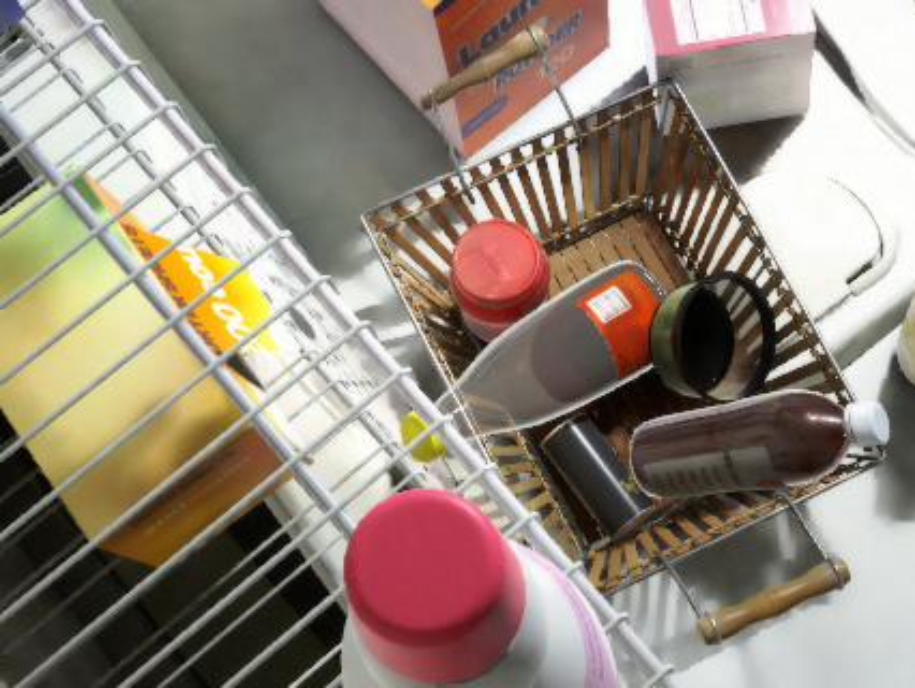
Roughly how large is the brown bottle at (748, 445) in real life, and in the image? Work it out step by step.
True size ≈ 16.5 cm
Edge pixels: (631, 469), (850, 425)
Apparent size = √((850 − 631)² + (469 − 425)²) = 223 px
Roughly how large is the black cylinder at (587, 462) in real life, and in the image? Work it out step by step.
True size ≈ 9.0 cm
Edge pixels: (560, 426), (635, 525)
Apparent size = √((635 − 560)² + (525 − 426)²) = 124 px
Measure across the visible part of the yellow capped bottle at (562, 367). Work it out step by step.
True size ≈ 7.7 cm
Edge pixels: (528, 314), (586, 405)
Apparent size = √((586 − 528)² + (405 − 314)²) = 108 px
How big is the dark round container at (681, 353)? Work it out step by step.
True size ≈ 9.1 cm
Edge pixels: (712, 273), (712, 402)
Apparent size = 402 − 273 = 129 px
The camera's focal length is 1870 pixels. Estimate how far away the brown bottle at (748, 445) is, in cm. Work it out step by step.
Distance from the camera = focal length × true size / apparent size = 1870 × 16.5 / 223 = 138.4 cm
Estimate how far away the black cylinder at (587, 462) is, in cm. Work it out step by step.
Distance from the camera = focal length × true size / apparent size = 1870 × 9.0 / 124 = 135.7 cm
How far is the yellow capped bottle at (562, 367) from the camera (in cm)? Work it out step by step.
Distance from the camera = focal length × true size / apparent size = 1870 × 7.7 / 108 = 133.3 cm
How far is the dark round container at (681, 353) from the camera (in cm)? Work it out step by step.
Distance from the camera = focal length × true size / apparent size = 1870 × 9.1 / 129 = 131.9 cm
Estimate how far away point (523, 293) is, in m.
1.30
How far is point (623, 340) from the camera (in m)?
1.35
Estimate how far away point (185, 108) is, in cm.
150.0
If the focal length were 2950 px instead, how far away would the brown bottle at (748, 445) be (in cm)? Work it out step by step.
Distance from the camera = focal length × true size / apparent size = 2950 × 16.5 / 223 = 218.3 cm
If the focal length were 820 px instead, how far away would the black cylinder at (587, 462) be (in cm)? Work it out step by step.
Distance from the camera = focal length × true size / apparent size = 820 × 9.0 / 124 = 59.5 cm
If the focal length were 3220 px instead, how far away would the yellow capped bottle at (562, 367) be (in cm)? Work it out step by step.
Distance from the camera = focal length × true size / apparent size = 3220 × 7.7 / 108 = 229.6 cm
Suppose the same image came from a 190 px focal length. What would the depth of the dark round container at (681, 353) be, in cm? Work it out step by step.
Distance from the camera = focal length × true size / apparent size = 190 × 9.1 / 129 = 13.4 cm
